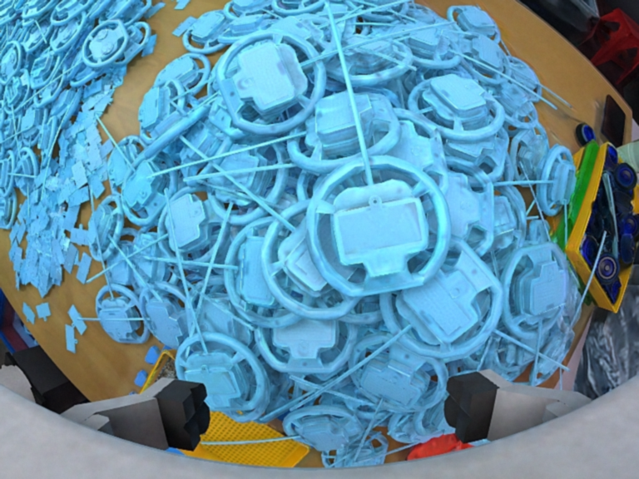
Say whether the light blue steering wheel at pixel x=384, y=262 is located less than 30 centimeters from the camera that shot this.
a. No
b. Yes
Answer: b. Yes
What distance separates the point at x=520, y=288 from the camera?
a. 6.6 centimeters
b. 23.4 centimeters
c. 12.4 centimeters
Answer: b. 23.4 centimeters
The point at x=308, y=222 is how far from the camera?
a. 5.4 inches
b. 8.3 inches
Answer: b. 8.3 inches
